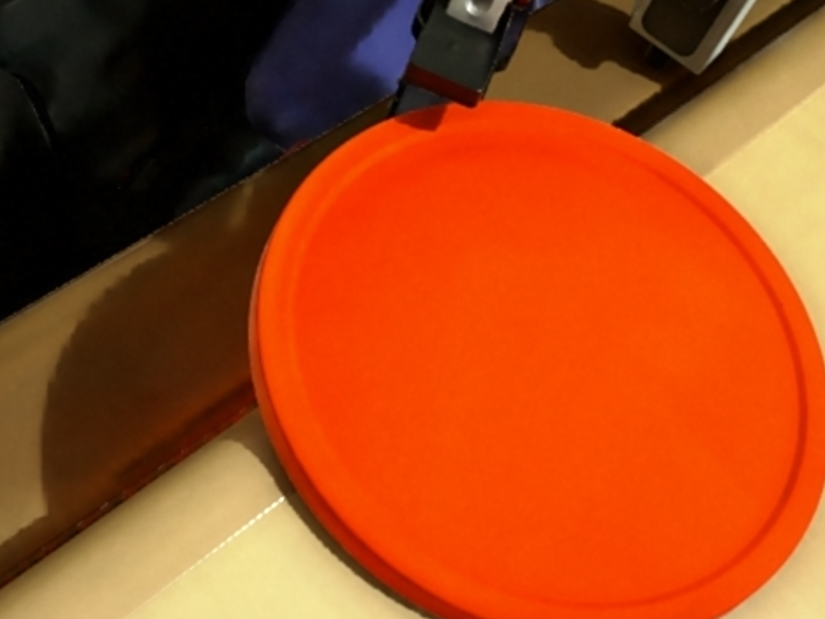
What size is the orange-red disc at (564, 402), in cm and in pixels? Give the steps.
Actual span ≈ 15.5 cm
Endpoints: (322, 160), (754, 592)
Span in the image = √((754 − 322)² + (592 − 160)²) = 611 px
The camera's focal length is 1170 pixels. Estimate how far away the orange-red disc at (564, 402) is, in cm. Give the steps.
Depth = focal length × actual span ÷ span in the image = 1170 × 15.5 ÷ 611 = 29.7 cm
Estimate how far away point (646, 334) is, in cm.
31.3
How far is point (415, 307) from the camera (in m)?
0.301
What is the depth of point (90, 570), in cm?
26.3
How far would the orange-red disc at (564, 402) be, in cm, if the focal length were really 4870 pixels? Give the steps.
Depth = focal length × actual span ÷ span in the image = 4870 × 15.5 ÷ 611 = 123.5 cm
